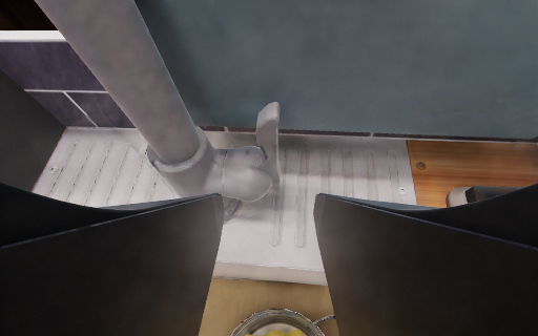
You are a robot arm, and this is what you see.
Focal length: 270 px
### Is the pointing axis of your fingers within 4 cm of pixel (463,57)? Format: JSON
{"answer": false}

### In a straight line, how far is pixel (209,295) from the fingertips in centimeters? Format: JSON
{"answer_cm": 21.2}

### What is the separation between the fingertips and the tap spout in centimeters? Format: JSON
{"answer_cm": 7.2}

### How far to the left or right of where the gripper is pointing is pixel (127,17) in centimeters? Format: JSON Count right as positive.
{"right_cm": -4.5}

